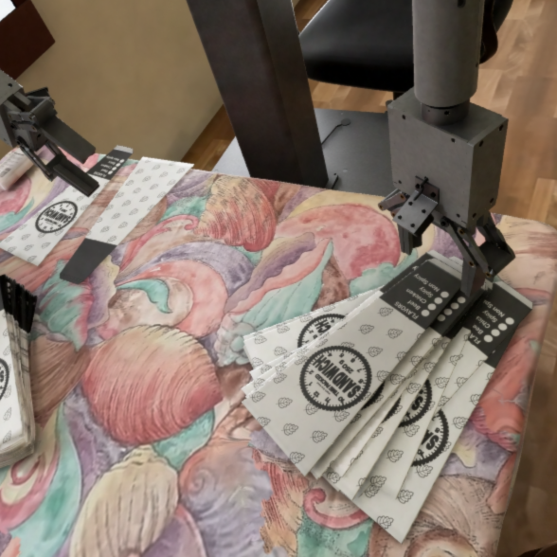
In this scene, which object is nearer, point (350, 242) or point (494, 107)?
point (350, 242)

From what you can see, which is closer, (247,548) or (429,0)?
(429,0)

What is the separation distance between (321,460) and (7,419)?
0.406m

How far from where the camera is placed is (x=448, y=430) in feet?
1.754

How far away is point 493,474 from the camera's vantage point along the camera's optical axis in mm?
503

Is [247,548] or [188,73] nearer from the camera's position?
[247,548]

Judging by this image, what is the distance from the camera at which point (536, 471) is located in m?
1.190

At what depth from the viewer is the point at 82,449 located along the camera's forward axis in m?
0.634

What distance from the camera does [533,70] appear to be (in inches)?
80.22

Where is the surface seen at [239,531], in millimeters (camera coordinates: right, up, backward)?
(-41, -261, -531)

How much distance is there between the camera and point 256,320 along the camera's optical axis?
0.686 meters

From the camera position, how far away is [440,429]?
53.7cm

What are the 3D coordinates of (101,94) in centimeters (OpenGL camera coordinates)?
(-60.7, 63.3, -177.7)

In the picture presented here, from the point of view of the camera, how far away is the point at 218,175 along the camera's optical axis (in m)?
0.901

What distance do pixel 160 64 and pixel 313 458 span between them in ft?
6.075

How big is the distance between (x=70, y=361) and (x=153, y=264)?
0.185 metres

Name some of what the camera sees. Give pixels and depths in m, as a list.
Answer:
- white paper pack (307, 422): 0.551 m
- white glue bottle (19, 160): 1.027 m

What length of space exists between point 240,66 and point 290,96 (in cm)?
12.0
